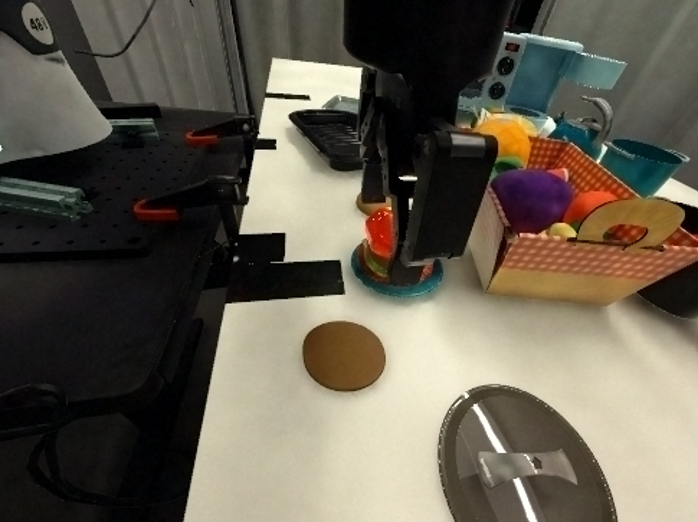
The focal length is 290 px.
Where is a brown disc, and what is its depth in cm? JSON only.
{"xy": [351, 368], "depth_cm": 22.3}
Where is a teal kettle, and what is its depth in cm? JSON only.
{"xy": [582, 141], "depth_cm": 62.7}
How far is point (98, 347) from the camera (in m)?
0.215
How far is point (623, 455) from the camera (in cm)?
20.7
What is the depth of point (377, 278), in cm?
28.3
